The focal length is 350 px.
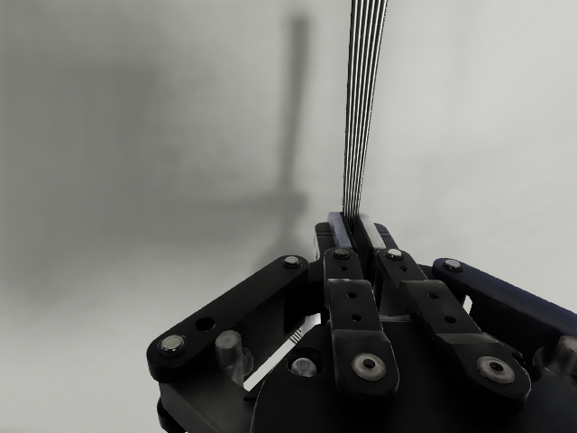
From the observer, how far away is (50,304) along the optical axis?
0.24 m

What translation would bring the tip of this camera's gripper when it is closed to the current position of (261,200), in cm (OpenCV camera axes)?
(-4.5, -1.6, 3.7)

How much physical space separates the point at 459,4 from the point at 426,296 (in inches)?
5.82

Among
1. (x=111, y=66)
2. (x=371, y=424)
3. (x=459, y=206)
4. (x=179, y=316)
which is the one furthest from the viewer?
(x=179, y=316)

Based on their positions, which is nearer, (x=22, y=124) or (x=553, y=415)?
(x=553, y=415)

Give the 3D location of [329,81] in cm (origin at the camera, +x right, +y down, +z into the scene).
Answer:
(2.1, -7.0, 17.9)

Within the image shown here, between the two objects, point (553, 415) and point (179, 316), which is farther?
point (179, 316)

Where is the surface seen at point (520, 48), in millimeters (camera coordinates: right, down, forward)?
(115, -83, 172)

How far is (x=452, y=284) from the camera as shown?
0.11 metres

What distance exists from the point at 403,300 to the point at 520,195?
14.9cm

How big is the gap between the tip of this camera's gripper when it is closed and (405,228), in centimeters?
6.1

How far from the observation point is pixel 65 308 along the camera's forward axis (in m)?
0.24

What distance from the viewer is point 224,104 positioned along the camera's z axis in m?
0.18

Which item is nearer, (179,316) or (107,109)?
(107,109)

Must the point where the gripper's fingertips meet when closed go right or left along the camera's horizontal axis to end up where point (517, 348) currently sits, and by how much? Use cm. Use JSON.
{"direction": "right", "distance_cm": 3.8}

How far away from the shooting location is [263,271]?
0.11 m

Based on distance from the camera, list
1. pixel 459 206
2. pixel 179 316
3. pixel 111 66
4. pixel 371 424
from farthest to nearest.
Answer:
pixel 179 316, pixel 459 206, pixel 111 66, pixel 371 424

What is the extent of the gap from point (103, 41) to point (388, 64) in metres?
0.14

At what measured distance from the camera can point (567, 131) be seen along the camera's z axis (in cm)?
18.8

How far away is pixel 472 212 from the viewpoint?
0.21m

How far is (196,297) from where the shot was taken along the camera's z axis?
9.22 inches

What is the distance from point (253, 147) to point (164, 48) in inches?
2.59

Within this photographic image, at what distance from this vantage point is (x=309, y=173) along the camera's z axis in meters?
0.20

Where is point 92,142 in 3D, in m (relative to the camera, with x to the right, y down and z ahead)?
(-0.109, -0.041, 0.193)

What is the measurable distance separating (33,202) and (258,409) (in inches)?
8.21

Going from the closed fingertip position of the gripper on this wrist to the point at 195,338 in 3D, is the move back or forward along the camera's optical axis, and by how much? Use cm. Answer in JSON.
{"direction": "back", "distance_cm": 8.4}

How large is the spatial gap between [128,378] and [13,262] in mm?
116
